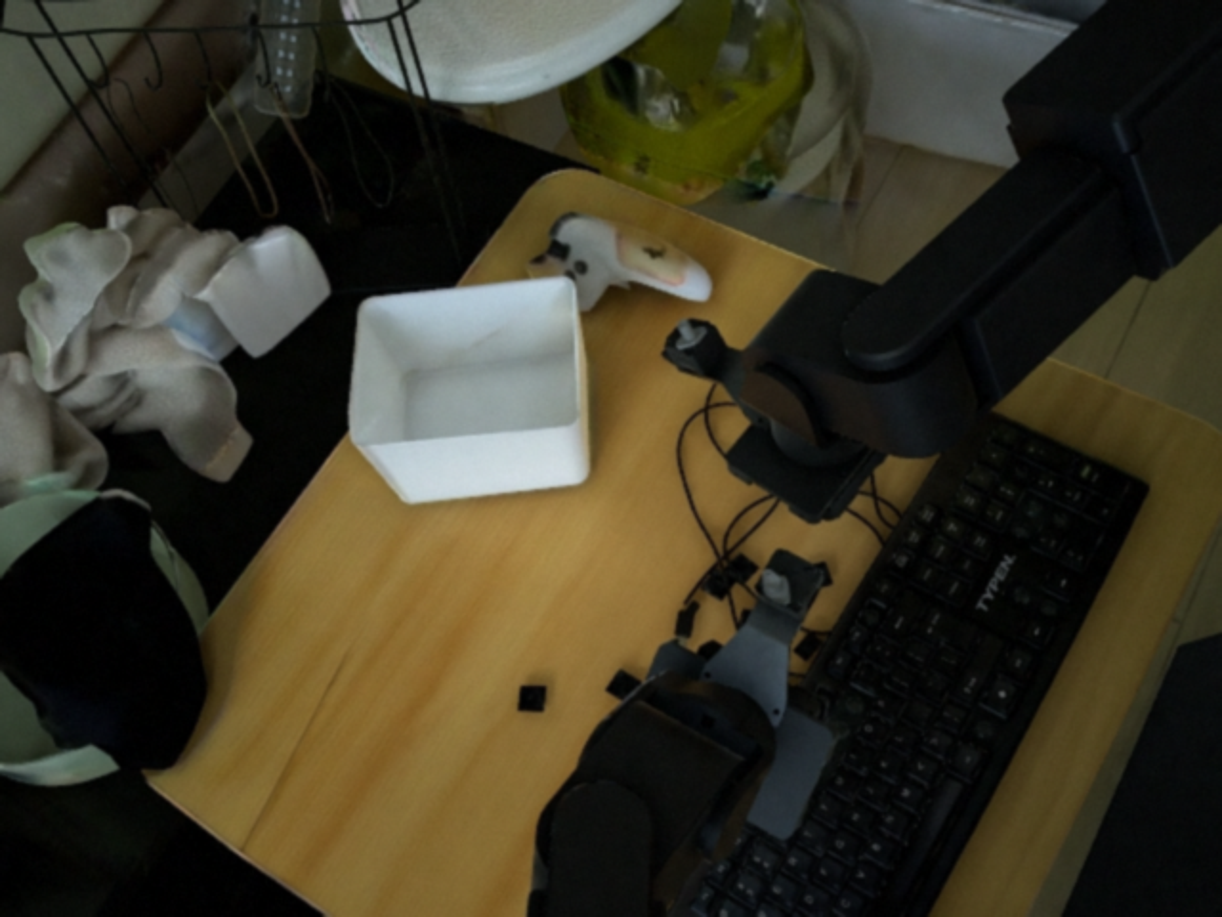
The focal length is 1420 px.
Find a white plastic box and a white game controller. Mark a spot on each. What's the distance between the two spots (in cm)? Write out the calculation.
White plastic box: pixel (451, 388), depth ~ 106.8 cm
White game controller: pixel (600, 266), depth ~ 105.6 cm
Gap across the image ~ 14.4 cm
Depth gap = 106.8 - 105.6 = 1.2 cm
Straight-line distance = sqrt(gap across the image**2 + depth gap**2) = sqrt(14.4**2 + 1.2**2) = 14.4 cm
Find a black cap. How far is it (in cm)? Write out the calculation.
Position in the image: (132, 654)
Edges: (53, 529), (142, 769)
Apparent size = sqrt((142 - 53)**2 + (769 - 529)**2) = 256 px
Real size ~ 18.3 cm
Distance = focal length * real size / apparent size = 1420 * 18.3 / 256 = 101.5 cm
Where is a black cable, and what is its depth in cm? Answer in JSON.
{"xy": [688, 614], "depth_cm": 95.0}
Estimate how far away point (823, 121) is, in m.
1.52
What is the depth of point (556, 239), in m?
1.06
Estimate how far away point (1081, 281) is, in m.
0.70
